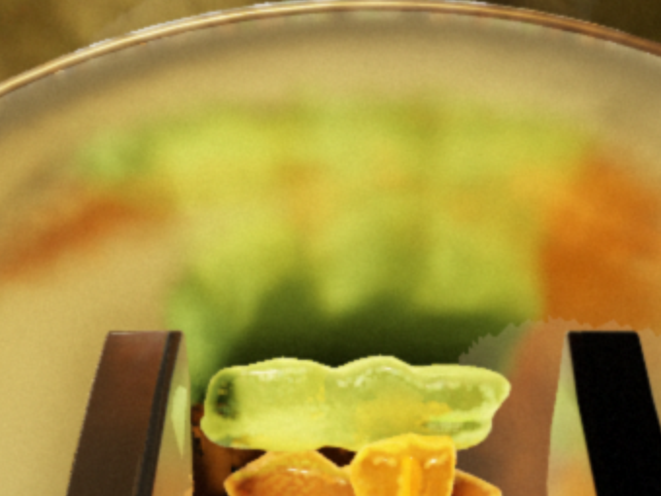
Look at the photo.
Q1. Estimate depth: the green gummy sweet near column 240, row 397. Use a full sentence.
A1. In this image, the depth of the green gummy sweet near column 240, row 397 is roughly 15.1 cm.

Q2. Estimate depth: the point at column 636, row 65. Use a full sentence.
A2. In this image, the depth of the point at column 636, row 65 is roughly 11.0 cm.

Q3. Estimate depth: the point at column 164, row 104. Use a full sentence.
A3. In this image, the depth of the point at column 164, row 104 is roughly 12.6 cm.

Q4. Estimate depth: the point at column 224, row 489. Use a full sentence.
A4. In this image, the depth of the point at column 224, row 489 is roughly 16.7 cm.

